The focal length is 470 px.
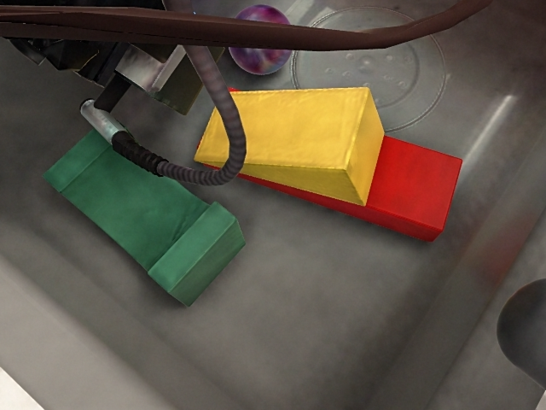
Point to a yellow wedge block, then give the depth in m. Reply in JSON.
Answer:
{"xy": [322, 133], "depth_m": 0.148}

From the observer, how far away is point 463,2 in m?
0.067

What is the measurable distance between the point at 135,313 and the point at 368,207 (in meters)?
0.085

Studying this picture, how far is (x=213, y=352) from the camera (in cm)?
15.6

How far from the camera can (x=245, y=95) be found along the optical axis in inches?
6.75

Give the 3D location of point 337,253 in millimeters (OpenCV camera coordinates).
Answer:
(23, 17, 171)

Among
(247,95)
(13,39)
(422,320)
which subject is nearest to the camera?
(13,39)

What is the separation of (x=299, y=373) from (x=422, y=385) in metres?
0.057

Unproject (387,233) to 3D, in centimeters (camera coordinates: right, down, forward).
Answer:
(4.2, 1.0, 17.3)

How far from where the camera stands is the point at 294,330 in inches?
6.38

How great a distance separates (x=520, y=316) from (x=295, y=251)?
120 mm

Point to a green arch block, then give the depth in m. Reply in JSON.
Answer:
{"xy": [160, 226], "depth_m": 0.166}

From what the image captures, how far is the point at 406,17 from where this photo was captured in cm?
20.6

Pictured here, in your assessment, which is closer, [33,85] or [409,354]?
[409,354]

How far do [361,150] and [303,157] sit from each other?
0.019 metres

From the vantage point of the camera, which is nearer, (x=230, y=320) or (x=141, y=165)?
(x=141, y=165)

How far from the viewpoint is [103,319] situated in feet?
0.402

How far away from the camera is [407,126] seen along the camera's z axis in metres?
0.188

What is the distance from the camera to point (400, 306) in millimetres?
159
